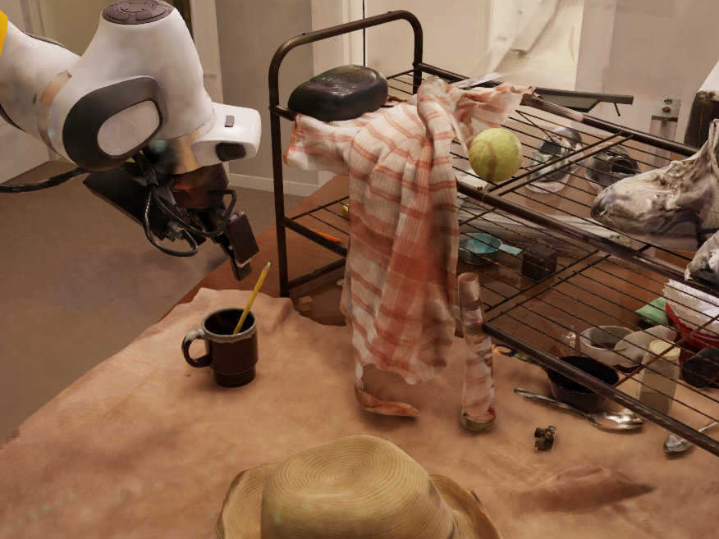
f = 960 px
how far away is the surface at (516, 339) from the camera in this shot
Use cm. Number only.
115.0
Seen from the camera, which is farther off, the surface at (591, 342) or the surface at (510, 454)?
surface at (591, 342)
dist the surface at (516, 339) to the surface at (591, 342)? Use cm. Number only.
29.2
With the surface at (521, 490) as zero, what's the depth of the surface at (339, 166)? Use cm. Number only.
18.3
Estimate how far from the lens the surface at (588, 104) is. Use cm. Number only.
151.7
Quick one: depth of the surface at (121, 3)? Use cm. Number only.
94.8
